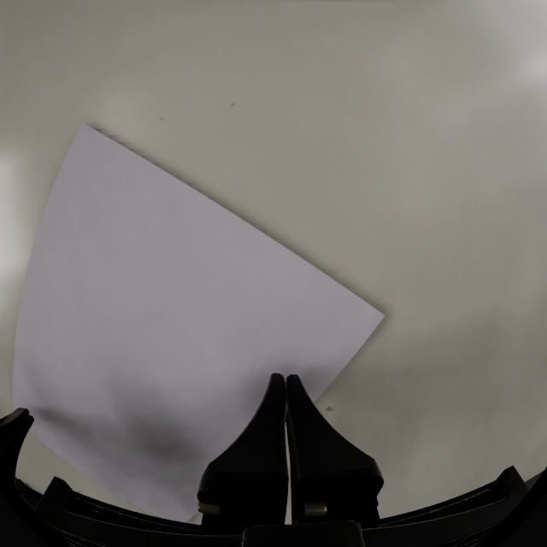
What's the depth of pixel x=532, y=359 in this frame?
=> 13.7 cm.
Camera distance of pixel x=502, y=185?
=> 11.3 cm.
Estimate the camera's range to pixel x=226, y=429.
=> 15.0 cm.
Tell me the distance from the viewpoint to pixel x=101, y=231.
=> 12.4 cm.
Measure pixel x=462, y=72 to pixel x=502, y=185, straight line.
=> 6.8 cm.
